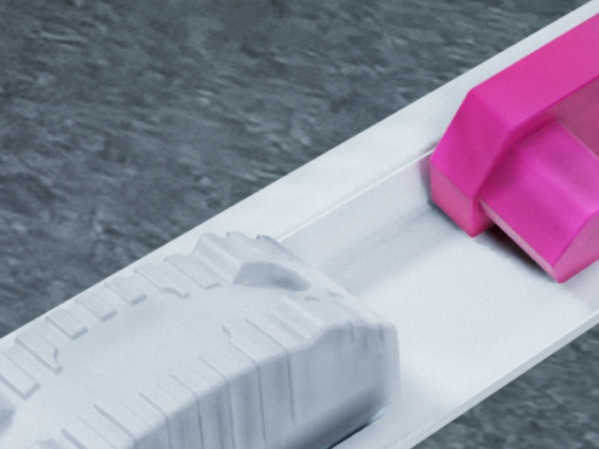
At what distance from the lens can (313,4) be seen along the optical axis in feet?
6.757

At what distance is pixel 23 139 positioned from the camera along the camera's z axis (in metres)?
1.927

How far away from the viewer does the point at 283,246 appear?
28.27 inches

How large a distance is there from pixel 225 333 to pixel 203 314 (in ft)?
0.033

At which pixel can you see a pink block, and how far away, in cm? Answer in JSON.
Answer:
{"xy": [544, 163], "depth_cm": 73.8}

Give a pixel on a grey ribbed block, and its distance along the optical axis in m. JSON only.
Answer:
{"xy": [199, 418], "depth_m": 0.651}

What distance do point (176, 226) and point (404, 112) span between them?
1.059 meters

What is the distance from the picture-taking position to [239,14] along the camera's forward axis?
2.051m

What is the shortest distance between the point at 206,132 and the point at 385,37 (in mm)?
188

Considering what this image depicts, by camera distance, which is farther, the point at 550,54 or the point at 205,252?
the point at 550,54

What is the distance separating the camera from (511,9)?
204.5cm

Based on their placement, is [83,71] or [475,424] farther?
[83,71]

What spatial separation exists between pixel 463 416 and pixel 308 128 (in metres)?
0.345

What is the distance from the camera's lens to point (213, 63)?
1.998 m

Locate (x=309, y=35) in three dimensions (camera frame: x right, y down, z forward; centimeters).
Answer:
(0.8, -15.5, 202.5)

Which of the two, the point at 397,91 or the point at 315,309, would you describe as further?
the point at 397,91

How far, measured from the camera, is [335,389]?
685mm

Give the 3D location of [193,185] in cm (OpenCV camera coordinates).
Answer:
(-8.0, -3.0, 187.5)

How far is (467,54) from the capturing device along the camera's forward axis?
78.60 inches
